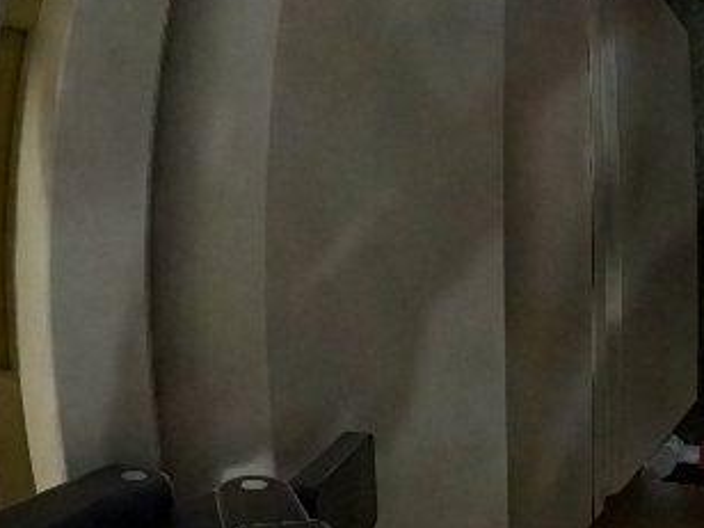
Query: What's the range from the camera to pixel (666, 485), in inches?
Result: It's 22.2 inches away.
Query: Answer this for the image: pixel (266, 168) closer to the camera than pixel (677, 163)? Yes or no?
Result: Yes.
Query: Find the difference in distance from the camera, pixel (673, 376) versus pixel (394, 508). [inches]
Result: About 12.1 inches.
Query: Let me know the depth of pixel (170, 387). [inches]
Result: Around 4.6 inches.
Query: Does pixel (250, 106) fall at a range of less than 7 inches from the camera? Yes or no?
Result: Yes.
